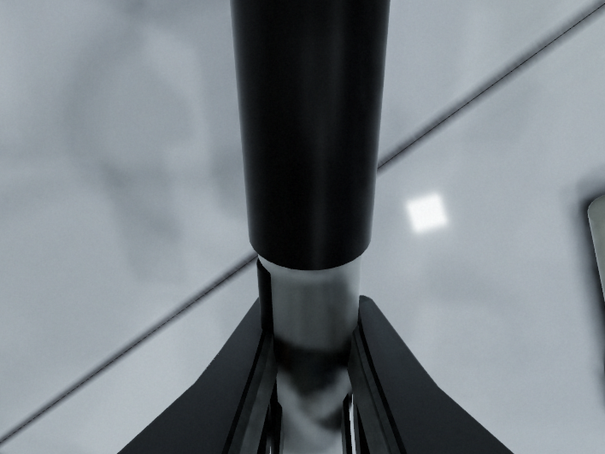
At what distance from the camera does pixel (230,331) appear? Give it in millimeters. Answer: The distance between the lens and pixel (230,331) is 204 mm.
Please tell me the depth of pixel (204,310) as seen from the camera. Give it in millimeters. Answer: The distance from the camera to pixel (204,310) is 198 mm.
How far is it from pixel (523,128) over to pixel (282,315)? Give it in millimeters. Answer: The actual distance between pixel (523,128) and pixel (282,315) is close to 113 mm.
Where along the depth axis is pixel (588,157), counting from the camera? Give it in millimeters. Answer: Pixel (588,157) is at a depth of 156 mm.
